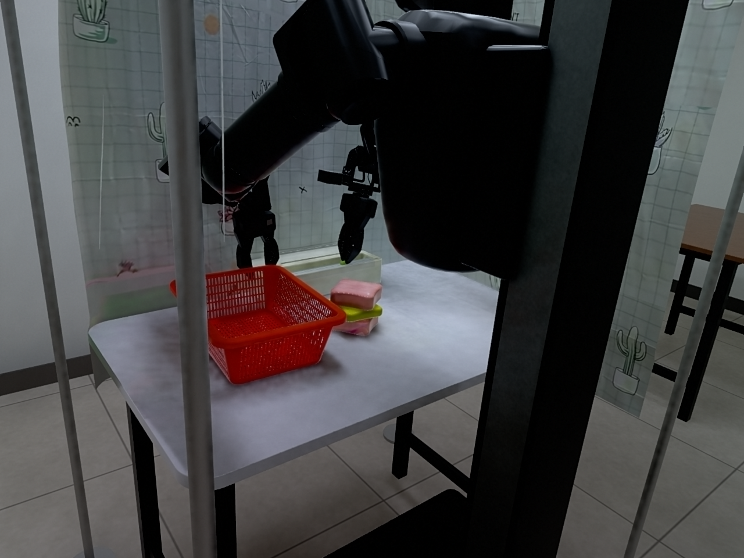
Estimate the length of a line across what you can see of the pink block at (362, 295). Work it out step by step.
Physical size ≈ 11.5 cm
Opposite edges: (330, 290), (380, 298)
Size in pixels = √((380 - 330)² + (298 - 290)²) = 51 px
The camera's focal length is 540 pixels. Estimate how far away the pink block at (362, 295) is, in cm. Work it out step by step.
Distance from the camera = focal length · physical size / size in pixels = 540 · 11.5 / 51 = 121.8 cm
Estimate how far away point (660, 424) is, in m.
2.260
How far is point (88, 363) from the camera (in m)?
2.315
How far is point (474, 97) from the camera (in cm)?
66.7
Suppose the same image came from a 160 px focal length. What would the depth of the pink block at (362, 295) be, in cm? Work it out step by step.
Distance from the camera = focal length · physical size / size in pixels = 160 · 11.5 / 51 = 36.1 cm
